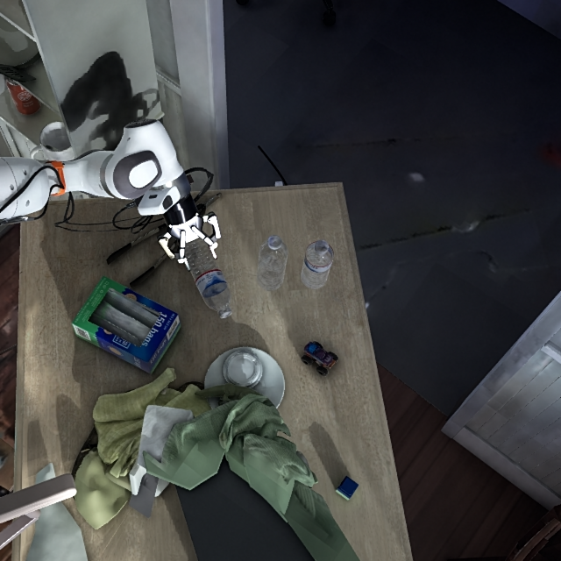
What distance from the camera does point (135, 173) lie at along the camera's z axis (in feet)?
4.969

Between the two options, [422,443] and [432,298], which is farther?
[432,298]

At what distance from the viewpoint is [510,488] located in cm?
254.7

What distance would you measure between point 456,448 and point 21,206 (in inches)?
69.52

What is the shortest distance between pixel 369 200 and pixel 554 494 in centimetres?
124.7

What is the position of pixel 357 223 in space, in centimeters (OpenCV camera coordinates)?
(29.3, -21.6, 292.2)

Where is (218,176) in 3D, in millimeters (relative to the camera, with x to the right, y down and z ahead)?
(-181, -304, 2237)

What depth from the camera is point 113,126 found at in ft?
6.300

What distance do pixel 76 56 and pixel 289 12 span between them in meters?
1.901

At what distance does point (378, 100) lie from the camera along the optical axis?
3171 mm

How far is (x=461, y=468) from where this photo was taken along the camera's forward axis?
8.413 feet

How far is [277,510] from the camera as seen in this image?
1.369 meters

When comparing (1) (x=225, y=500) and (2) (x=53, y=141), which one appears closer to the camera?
(1) (x=225, y=500)

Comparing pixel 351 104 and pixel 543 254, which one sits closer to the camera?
pixel 543 254

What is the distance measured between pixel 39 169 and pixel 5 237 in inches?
61.24

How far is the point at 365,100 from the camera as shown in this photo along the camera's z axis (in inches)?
124.69

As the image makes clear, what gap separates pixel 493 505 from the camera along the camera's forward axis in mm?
2521
